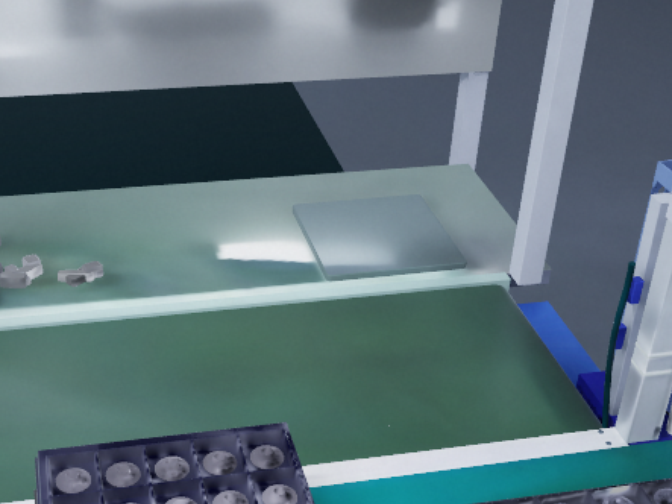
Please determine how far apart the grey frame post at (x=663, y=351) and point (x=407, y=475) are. 1.2 ft
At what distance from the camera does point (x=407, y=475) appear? 4.8 ft
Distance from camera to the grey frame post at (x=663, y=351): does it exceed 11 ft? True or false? False
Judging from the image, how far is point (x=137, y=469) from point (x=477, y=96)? 3.8 ft
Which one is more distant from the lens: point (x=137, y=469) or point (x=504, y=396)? Point (x=504, y=396)
